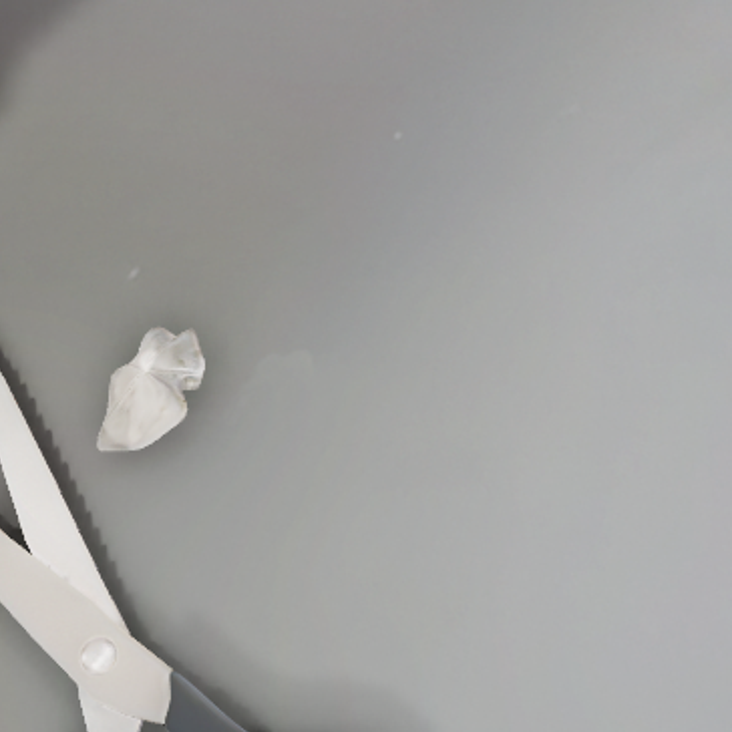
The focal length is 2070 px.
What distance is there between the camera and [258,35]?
52.7 cm

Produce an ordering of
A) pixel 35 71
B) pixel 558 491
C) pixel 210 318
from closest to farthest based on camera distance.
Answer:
pixel 558 491 → pixel 210 318 → pixel 35 71

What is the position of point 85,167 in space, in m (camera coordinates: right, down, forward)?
(-0.071, -0.050, 0.521)

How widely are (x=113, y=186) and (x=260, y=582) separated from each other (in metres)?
0.112

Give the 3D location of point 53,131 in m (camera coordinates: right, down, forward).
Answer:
(-0.080, -0.060, 0.527)

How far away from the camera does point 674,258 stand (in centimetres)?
48.3

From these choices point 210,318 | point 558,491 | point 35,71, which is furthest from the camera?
point 35,71

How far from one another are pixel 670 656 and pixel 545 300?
0.089 m

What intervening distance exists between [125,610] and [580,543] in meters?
0.104

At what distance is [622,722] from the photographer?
44.4cm

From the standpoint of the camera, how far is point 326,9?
1.728ft

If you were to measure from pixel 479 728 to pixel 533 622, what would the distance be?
1.02 inches

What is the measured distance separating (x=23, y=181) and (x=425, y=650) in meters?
0.161

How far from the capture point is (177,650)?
46.8cm

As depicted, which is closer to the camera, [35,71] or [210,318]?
[210,318]

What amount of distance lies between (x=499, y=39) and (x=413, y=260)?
0.064 m

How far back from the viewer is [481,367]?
1.579 feet

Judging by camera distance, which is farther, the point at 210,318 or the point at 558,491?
the point at 210,318

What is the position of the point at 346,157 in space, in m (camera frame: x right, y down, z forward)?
(-0.005, -0.051, 0.509)

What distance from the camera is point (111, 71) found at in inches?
20.90

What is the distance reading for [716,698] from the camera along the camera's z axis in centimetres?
44.3

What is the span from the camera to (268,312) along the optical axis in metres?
0.496
